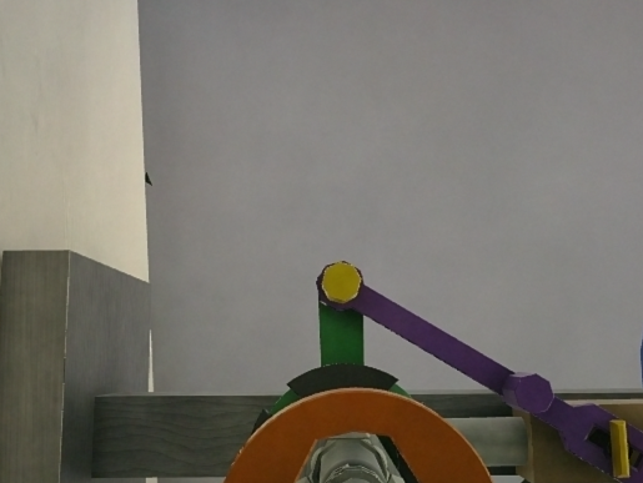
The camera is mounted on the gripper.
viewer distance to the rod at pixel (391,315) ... 11.9 inches
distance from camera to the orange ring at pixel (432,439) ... 5.2 inches
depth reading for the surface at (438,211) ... 23.4 inches
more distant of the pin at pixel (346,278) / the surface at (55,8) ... the surface at (55,8)
